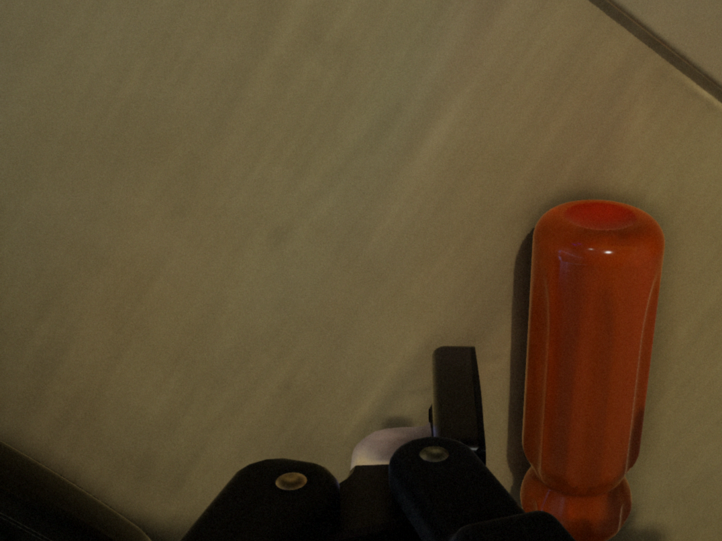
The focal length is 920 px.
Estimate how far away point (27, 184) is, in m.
0.20
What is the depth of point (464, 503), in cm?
10.9
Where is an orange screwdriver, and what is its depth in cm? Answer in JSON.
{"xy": [584, 438], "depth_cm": 21.8}
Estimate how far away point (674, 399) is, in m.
0.25
